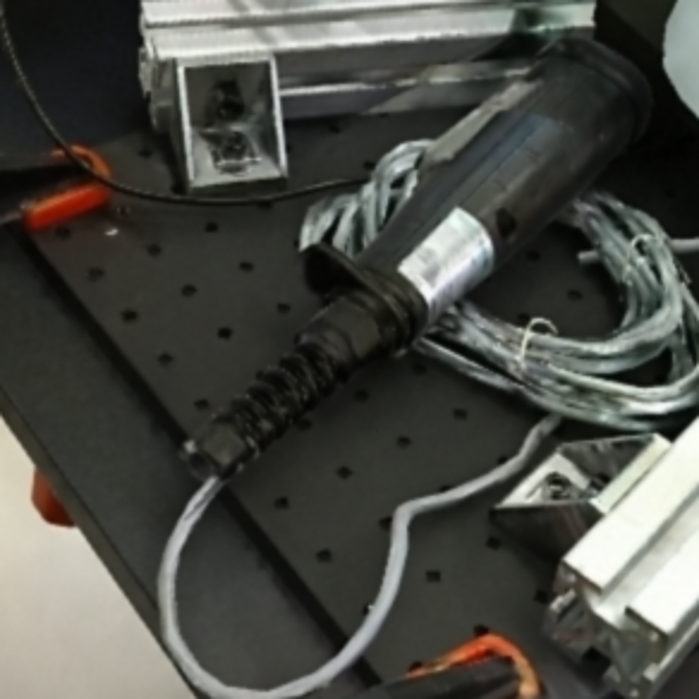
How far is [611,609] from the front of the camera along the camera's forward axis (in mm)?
533

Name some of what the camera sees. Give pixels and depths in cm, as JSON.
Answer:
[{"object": "grey cable", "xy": [542, 369], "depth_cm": 60.5}]

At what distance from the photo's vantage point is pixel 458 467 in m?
0.602

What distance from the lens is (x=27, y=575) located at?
142.4 centimetres

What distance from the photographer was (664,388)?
1.972 ft

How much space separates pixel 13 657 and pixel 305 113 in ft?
2.528

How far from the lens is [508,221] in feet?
2.062

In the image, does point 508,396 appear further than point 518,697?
Yes

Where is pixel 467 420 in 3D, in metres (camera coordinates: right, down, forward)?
(0.042, 0.025, 0.617)

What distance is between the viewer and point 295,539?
57.5cm

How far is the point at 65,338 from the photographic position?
64.3cm

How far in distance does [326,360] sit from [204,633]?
0.097 meters

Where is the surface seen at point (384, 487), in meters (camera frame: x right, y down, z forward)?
(0.012, 0.046, 0.593)

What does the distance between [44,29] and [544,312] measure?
268mm

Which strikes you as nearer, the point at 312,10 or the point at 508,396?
the point at 508,396

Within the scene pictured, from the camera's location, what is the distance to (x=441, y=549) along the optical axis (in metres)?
0.577

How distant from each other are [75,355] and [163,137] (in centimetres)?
11.4
